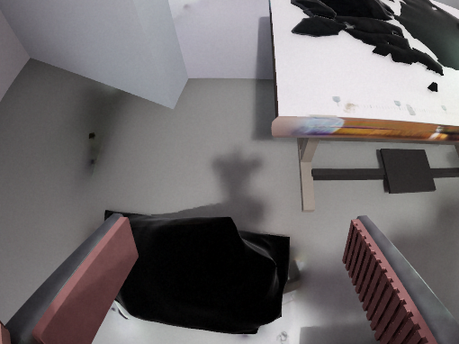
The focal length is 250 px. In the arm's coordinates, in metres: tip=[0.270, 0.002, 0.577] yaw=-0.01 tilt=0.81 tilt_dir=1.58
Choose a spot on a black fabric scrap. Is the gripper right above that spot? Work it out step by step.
Black fabric scrap: pixel (305, 25)
Going straight down, the gripper lands at: (254, 274)
Gap right in the picture ≈ 0.098 m
Gap up in the picture ≈ 0.380 m
Picture right, in the arm's axes = (cos(yaw), sin(yaw)) = (cos(-0.01), sin(-0.01)) = (1.000, -0.010)
Picture up, in the arm's axes = (-sin(yaw), cos(yaw)) = (0.010, 1.000)
Move = gap right * picture right + gap up * picture up = 0.098 * (1.000, -0.010) + 0.380 * (0.010, 1.000) = (0.102, 0.379) m
Target = tip + move = (0.270, 0.002) + (0.102, 0.379) = (0.372, 0.381) m
Distance to move = sqrt(0.102^2 + 0.379^2) = 0.392 m
Lined up (within 0.02 m)? 0.392 >= 0.02, so no
